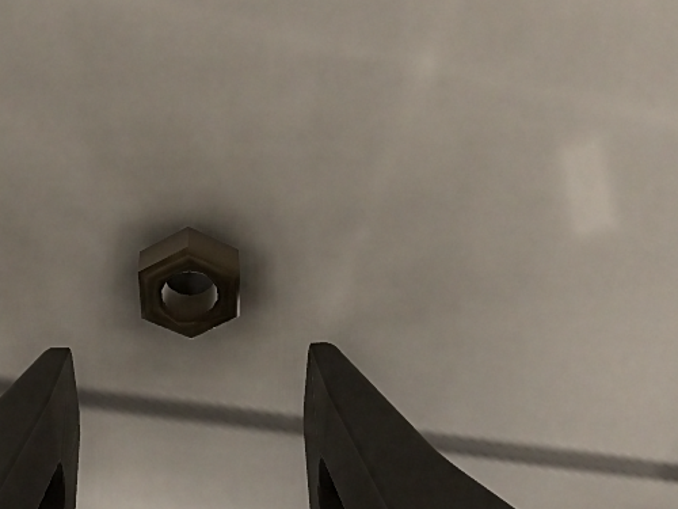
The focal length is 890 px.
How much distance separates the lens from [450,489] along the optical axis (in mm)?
76

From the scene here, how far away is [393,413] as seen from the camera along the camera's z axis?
92 mm

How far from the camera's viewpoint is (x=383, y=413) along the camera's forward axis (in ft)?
0.300

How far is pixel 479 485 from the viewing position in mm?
78

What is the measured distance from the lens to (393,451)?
0.083m

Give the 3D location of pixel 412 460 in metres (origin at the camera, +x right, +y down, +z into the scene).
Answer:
(0.006, 0.019, 0.081)

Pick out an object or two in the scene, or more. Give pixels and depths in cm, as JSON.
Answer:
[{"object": "dark metal nut", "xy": [190, 312], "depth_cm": 11.5}]

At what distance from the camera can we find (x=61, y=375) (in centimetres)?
10.0

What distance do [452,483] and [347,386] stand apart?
0.023 meters

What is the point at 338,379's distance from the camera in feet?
0.328

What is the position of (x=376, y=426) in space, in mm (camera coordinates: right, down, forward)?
(4, 17, 88)

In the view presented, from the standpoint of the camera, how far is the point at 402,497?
0.075 metres
